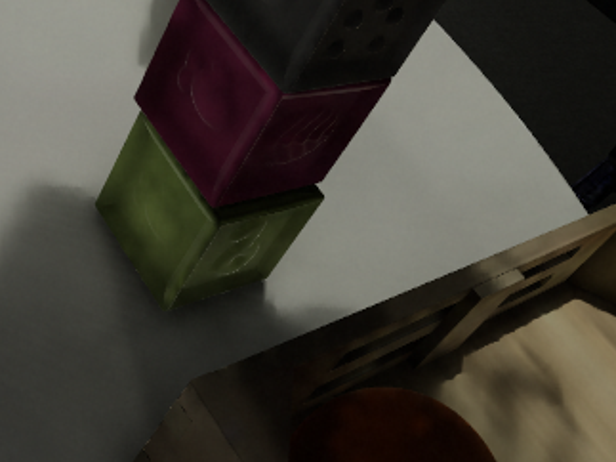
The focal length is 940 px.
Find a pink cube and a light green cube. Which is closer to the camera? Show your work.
Pink cube: pixel (210, 73), depth ≈ 30.5 cm
Light green cube: pixel (170, 241), depth ≈ 33.7 cm
Comparison: 30.5 < 33.7
Closer: pink cube
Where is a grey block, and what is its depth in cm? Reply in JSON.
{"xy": [346, 0], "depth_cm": 26.7}
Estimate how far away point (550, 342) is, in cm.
42.0
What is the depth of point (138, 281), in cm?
35.0
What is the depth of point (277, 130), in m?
0.303
